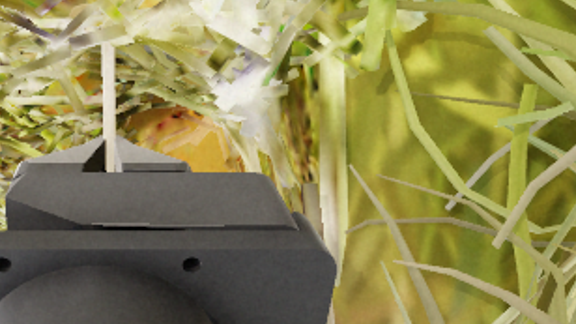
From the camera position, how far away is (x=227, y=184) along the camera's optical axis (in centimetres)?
11.9

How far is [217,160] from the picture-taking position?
0.875 ft

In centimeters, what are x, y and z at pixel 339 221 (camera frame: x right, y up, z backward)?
(1.3, -1.8, -17.4)

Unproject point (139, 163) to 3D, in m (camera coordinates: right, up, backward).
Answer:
(-0.041, -0.001, -0.117)

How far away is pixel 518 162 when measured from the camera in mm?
170

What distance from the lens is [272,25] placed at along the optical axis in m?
0.149

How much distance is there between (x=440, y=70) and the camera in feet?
0.583

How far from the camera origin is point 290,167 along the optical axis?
0.647 feet

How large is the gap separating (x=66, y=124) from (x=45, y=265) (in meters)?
0.114

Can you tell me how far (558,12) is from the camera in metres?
0.166

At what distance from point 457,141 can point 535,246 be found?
0.037m

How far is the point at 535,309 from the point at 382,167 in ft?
0.172

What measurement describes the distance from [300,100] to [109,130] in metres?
0.078

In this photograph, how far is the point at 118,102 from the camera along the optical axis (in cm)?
17.7
